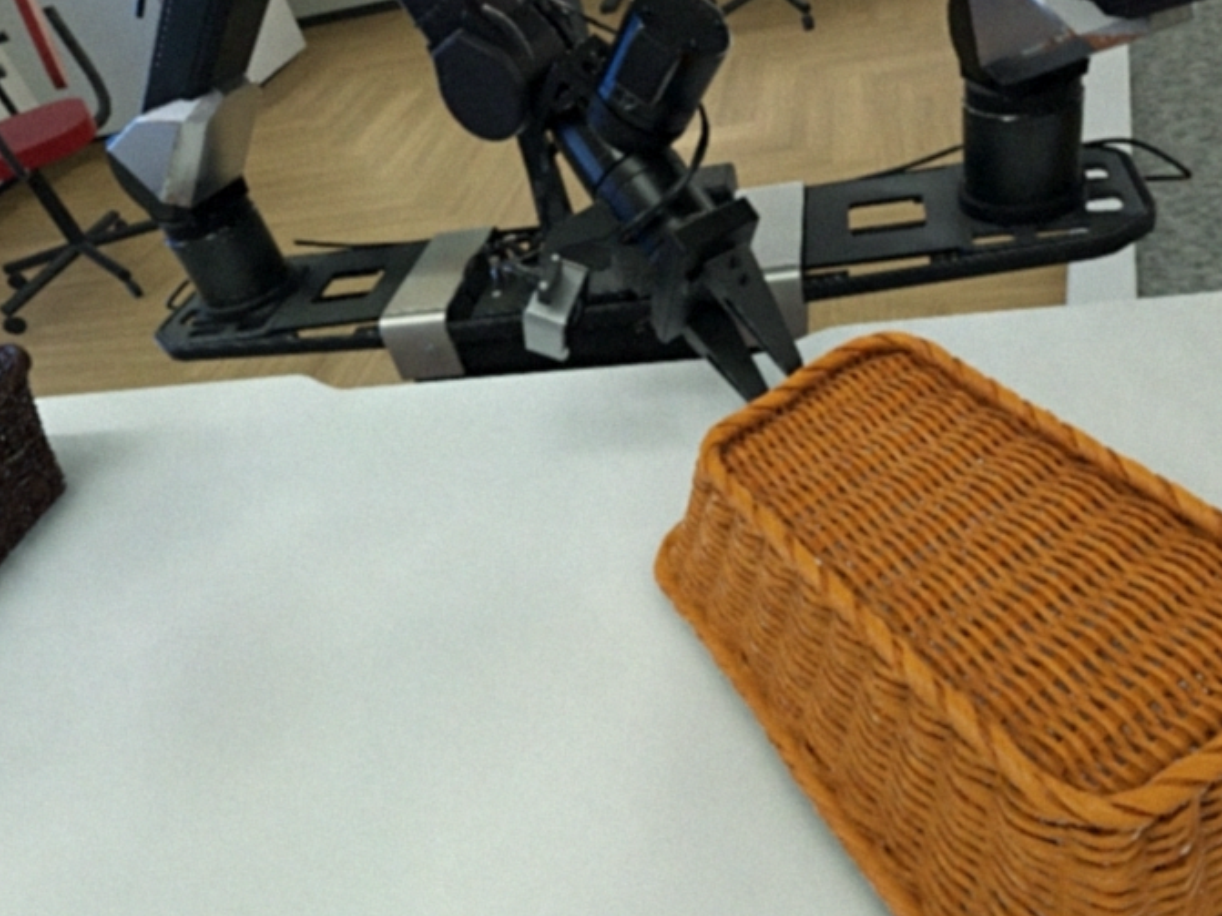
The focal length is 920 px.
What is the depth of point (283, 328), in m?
0.787
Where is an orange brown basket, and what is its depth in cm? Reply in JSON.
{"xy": [949, 767], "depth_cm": 29.8}
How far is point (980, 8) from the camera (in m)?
0.574
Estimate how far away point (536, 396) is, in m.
0.632
